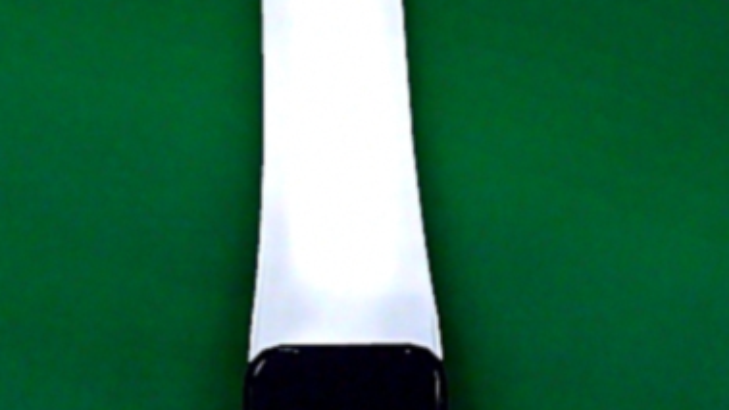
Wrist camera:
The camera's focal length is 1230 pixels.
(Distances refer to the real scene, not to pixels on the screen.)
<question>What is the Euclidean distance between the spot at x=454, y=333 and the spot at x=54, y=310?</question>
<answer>5.1 cm</answer>
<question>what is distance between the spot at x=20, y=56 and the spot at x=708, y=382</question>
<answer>9.9 cm</answer>
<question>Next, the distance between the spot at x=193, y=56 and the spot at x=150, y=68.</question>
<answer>0.6 cm</answer>
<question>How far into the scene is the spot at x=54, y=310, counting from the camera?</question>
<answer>15.6 cm</answer>
